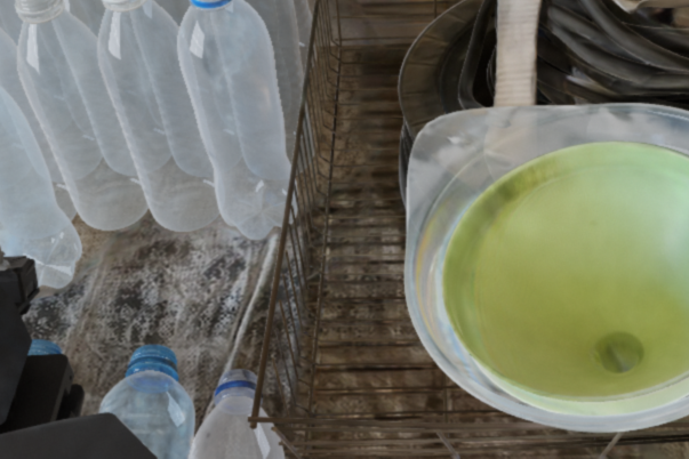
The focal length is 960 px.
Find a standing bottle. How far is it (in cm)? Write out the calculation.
Location: (217, 54)
Endpoints: (194, 111), (278, 90)
Span in the image = √((278 - 194)² + (111 - 90)²) = 87 px
True span ≈ 5.9 cm
Depth = focal length × true span / span in the image = 960 × 5.9 / 87 = 65.1 cm
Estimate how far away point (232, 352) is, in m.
0.677
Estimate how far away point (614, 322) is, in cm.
58.2
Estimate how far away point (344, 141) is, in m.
0.820
